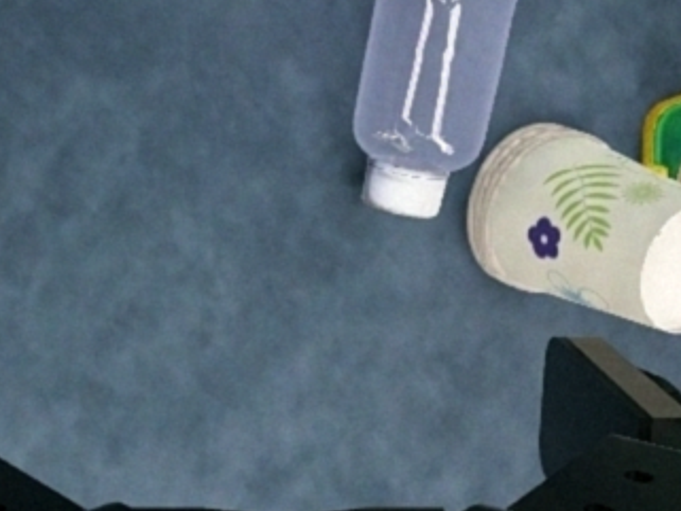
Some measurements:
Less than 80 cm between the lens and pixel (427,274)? yes
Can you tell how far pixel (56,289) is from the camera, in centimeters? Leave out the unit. 42.1
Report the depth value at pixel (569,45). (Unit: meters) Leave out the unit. 0.503
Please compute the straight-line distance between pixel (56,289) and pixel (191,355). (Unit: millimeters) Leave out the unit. 68
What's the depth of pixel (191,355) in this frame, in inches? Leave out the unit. 18.1
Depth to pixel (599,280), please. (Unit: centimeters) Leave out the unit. 44.3
